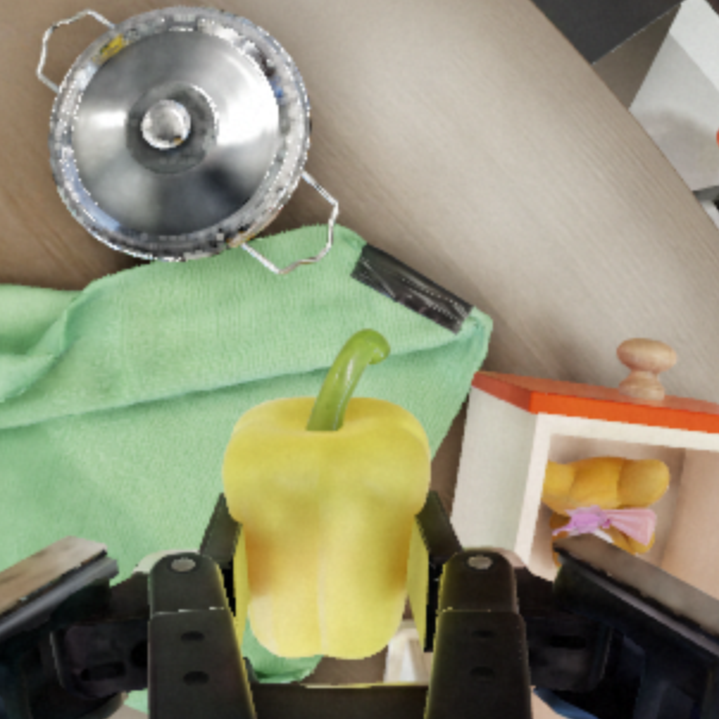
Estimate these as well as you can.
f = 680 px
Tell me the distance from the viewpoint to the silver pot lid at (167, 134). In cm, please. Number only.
22.6

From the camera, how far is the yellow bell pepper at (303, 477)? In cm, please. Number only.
13.1

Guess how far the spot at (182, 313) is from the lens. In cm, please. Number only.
26.7

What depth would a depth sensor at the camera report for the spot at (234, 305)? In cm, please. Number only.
26.9

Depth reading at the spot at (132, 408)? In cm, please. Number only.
27.6

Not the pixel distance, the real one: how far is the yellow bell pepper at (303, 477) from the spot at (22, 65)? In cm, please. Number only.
24.0

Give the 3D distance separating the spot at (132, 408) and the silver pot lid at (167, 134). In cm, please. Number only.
11.6

